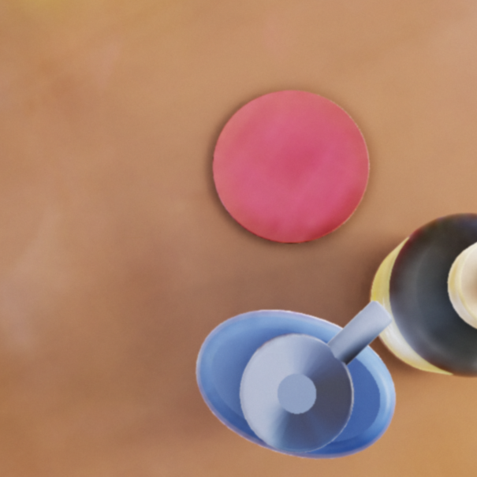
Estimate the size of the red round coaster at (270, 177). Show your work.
Physical size ~ 9.2 cm
Edges: (236, 221), (345, 112)
Apparent size = sqrt((345 - 236)**2 + (221 - 112)**2) = 154 px
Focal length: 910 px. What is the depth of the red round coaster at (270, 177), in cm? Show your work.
Depth = focal length * physical size / apparent size = 910 * 9.2 / 154 = 54.4 cm
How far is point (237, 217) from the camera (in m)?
0.53
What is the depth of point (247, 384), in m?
0.28
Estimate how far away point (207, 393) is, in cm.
34.8
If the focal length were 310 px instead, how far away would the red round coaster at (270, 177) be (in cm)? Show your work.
Depth = focal length * physical size / apparent size = 310 * 9.2 / 154 = 18.5 cm
